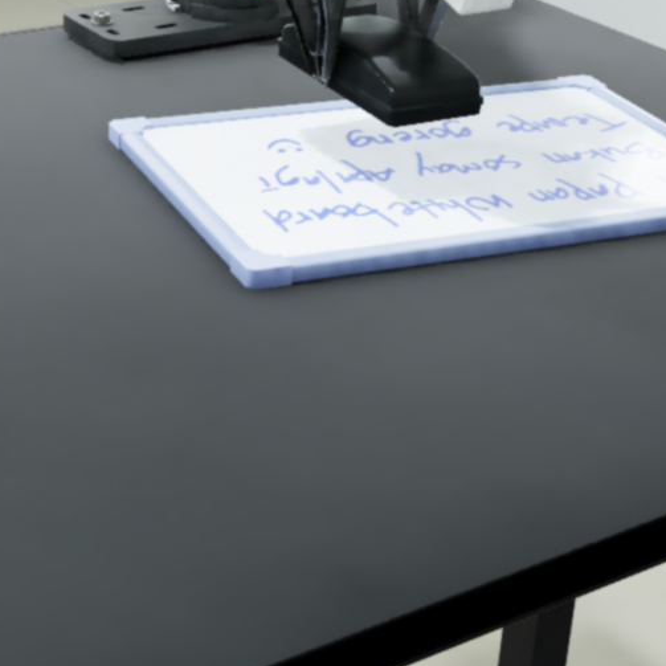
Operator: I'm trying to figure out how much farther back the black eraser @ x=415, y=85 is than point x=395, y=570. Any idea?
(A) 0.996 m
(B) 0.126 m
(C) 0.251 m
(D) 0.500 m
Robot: (C)
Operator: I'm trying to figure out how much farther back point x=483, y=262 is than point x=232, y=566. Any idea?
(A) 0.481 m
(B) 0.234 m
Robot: (B)
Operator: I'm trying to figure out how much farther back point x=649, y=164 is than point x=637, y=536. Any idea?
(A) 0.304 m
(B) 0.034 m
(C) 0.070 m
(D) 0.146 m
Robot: (A)
